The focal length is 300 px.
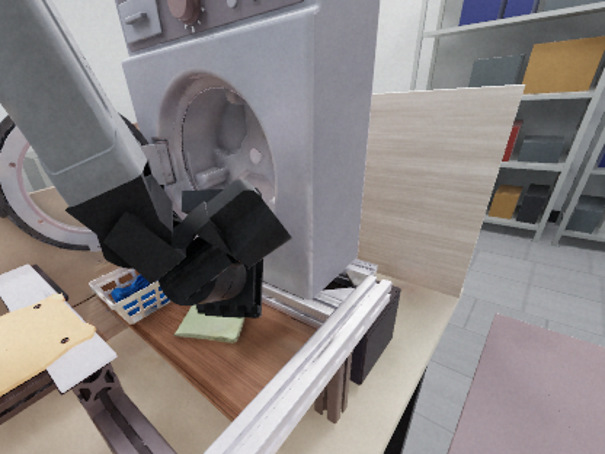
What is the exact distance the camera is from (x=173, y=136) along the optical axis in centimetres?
53.1

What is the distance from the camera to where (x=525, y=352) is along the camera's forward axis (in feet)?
1.924

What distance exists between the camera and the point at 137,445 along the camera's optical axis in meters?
0.256

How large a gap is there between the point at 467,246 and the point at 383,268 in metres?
0.193

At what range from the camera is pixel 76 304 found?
51.2 cm

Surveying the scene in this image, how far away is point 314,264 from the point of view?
434mm

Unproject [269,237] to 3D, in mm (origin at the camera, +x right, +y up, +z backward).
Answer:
(-32, -12, -255)

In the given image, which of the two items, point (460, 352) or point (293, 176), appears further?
point (460, 352)

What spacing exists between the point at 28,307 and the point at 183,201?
0.825ft

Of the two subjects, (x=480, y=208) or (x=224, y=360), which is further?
(x=480, y=208)

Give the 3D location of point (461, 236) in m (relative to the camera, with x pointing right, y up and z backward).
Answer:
(0.309, -0.030, -0.681)

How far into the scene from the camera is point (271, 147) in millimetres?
387

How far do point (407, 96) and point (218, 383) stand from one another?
0.606 m

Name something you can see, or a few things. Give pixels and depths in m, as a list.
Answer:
- cream plastic basket (118, 307): 0.401 m
- washing machine dial (186, 5): 0.378 m
- washing machine soap drawer (137, 16): 0.435 m

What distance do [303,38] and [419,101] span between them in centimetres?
38.5

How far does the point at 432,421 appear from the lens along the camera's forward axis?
118.9cm

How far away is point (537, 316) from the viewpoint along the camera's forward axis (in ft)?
5.776

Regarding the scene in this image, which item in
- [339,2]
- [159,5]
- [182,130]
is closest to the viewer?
[339,2]
